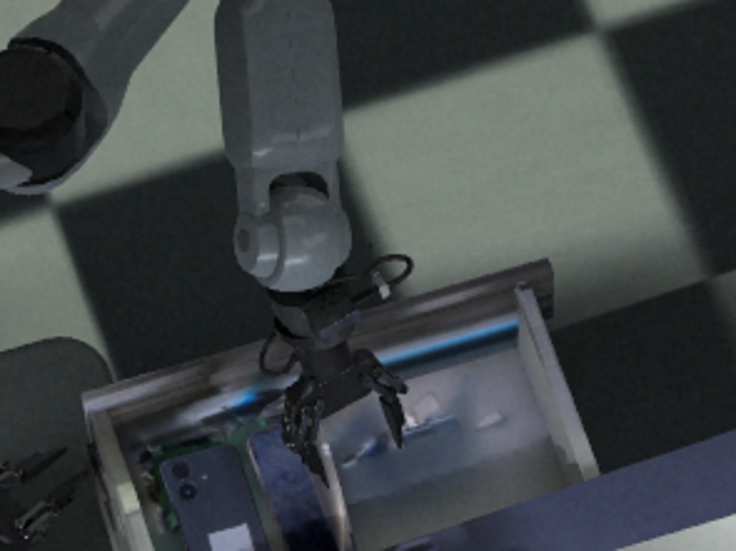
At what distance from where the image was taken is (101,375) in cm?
458.3

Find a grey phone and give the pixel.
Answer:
[213, 539]

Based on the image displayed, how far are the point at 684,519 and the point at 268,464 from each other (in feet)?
1.41

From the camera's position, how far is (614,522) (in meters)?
3.85

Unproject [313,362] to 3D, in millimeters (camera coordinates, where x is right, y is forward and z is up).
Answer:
(-51, 3740, -80)

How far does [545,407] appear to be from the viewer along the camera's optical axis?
4.01 meters

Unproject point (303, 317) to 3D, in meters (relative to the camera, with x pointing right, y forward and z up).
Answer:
(-0.059, 3.683, -0.038)

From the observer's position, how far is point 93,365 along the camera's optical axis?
4588 mm

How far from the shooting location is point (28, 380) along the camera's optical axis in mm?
4580

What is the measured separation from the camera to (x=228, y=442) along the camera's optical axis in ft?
13.22

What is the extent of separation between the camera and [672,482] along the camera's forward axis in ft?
12.69

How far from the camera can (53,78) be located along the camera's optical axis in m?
3.49
